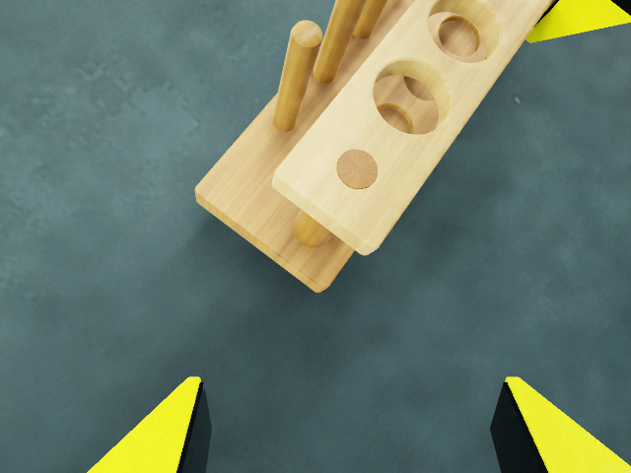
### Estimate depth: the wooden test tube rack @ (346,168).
5.4 inches.

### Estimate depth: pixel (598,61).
12.1 inches.

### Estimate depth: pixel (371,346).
9.7 inches.

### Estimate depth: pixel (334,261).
8.0 inches.

